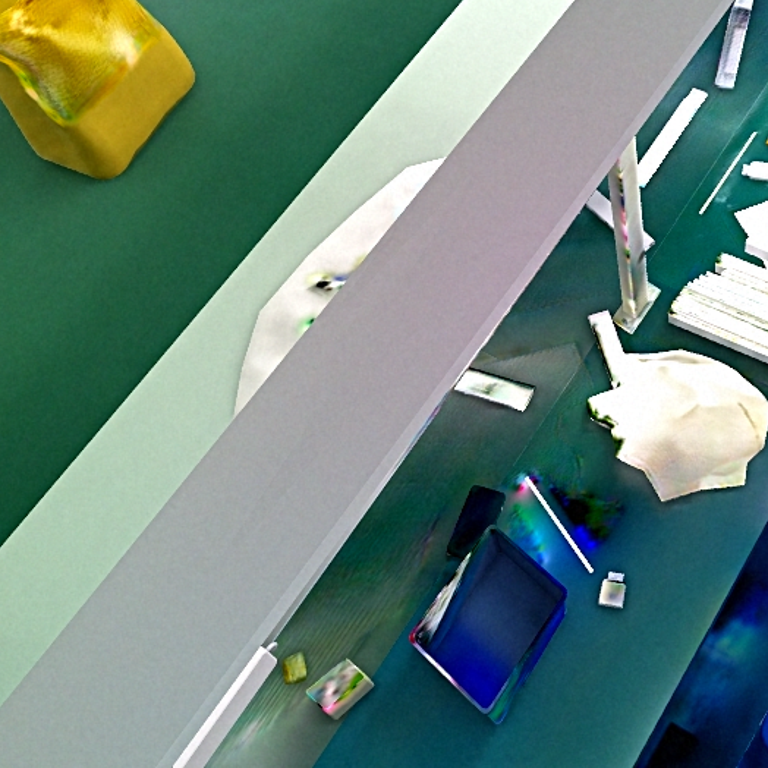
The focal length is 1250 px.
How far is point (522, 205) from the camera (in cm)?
101.3
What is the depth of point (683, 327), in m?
2.391
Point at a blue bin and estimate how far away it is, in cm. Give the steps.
Pixel: (472, 648)
Edges: (452, 682), (538, 564)
Size in pixels = √((538 − 452)² + (682 − 564)²) = 146 px
Actual size ≈ 24.3 cm
Depth = focal length × actual size ÷ size in pixels = 1250 × 24.3 ÷ 146 = 208.0 cm
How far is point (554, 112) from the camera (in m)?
1.062
